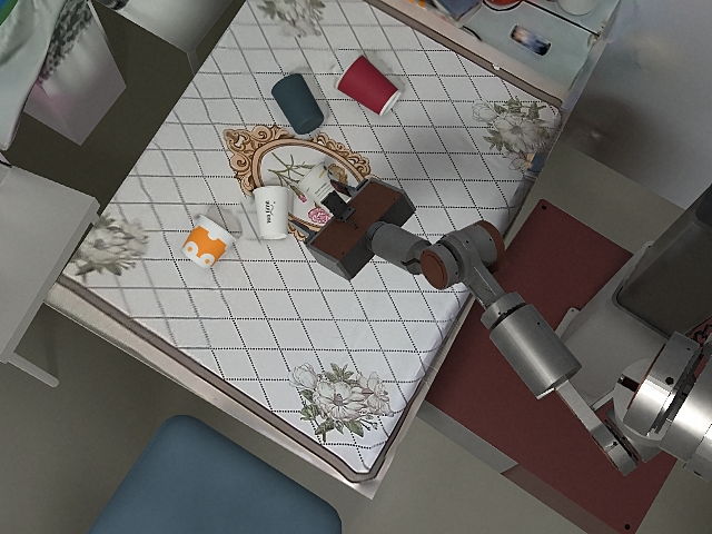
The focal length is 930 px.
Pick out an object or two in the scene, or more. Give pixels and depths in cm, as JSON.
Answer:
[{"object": "dark teal cup", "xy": [286, 96], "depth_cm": 180.6}, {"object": "red paper cup", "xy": [353, 79], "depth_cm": 180.8}, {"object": "white paper cup", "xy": [276, 213], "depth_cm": 174.2}, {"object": "small flat rectangle", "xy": [533, 41], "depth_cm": 191.3}]

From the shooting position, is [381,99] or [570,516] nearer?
[381,99]

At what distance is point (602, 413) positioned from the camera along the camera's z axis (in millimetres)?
2102

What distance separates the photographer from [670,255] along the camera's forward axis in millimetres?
1341

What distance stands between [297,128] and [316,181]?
0.414ft

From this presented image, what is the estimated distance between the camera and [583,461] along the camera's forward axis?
2.070 m

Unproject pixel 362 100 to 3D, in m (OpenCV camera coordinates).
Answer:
(0.012, -0.328, 1.827)

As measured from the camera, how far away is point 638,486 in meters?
2.054

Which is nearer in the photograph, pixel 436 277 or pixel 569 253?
pixel 436 277

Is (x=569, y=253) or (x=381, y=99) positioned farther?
(x=569, y=253)

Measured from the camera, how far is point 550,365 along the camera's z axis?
1.182m

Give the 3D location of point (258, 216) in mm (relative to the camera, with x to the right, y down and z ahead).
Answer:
(-184, -96, 1756)

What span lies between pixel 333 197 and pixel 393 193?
0.092 m

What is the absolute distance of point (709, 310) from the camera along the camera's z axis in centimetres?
140.9

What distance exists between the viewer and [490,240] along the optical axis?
4.172ft

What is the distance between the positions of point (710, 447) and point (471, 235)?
1.873ft

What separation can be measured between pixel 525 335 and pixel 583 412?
120 mm

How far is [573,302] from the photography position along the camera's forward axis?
2179 mm
